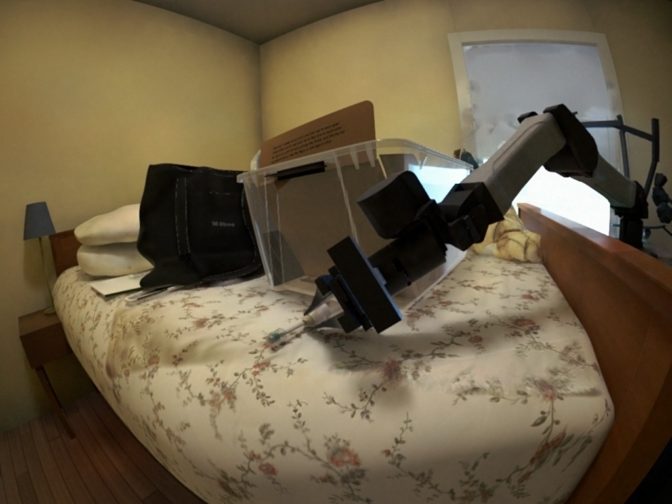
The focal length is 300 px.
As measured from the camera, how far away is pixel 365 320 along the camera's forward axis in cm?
31.6

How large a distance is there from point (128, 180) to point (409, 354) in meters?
1.773

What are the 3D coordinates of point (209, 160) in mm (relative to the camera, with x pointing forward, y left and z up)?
(1940, 911, 660)

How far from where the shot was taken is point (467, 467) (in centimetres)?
22.7

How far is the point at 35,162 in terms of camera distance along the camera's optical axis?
2.921ft

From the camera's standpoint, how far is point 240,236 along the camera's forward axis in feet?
2.593

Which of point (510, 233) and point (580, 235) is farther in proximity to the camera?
point (510, 233)

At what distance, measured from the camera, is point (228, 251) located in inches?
30.09

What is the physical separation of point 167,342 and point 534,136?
25.64 inches

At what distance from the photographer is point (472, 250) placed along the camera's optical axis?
0.894 metres

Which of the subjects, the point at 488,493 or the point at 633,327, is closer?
the point at 633,327

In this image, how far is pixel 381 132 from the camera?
1903 millimetres

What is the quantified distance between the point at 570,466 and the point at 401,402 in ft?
0.716

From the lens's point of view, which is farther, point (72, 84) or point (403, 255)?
point (72, 84)

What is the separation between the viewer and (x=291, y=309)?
0.534 m

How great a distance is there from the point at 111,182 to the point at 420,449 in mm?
1828

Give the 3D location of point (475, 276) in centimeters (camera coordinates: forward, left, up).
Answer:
(62.2, -31.7, -5.6)
